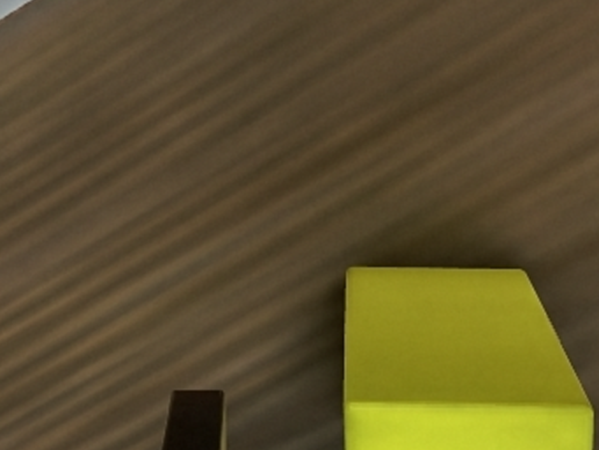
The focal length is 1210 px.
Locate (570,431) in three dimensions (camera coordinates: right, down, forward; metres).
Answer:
(0.033, 0.025, 0.151)

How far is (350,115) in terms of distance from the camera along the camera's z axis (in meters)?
0.202

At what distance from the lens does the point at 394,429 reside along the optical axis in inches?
5.94

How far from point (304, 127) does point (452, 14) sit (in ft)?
0.100

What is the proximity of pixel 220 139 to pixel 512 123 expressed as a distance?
0.160 feet

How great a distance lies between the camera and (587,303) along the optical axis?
212 millimetres

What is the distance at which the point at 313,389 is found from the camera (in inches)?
8.51

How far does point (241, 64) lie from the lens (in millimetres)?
200

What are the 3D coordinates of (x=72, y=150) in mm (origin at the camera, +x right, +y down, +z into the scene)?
(-39, -13, 204)

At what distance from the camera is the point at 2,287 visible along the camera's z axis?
0.691 ft

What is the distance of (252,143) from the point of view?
0.668 ft

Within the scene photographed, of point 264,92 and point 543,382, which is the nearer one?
point 543,382

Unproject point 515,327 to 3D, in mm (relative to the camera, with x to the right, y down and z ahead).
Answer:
(31, 15, 179)

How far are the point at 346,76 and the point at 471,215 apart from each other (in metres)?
0.032

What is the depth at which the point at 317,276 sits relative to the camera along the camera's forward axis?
0.210 meters

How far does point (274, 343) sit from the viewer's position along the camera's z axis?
21.4 centimetres

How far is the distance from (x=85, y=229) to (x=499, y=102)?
2.90 inches

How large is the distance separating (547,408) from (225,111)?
0.079 metres

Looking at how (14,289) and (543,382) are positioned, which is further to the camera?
(14,289)
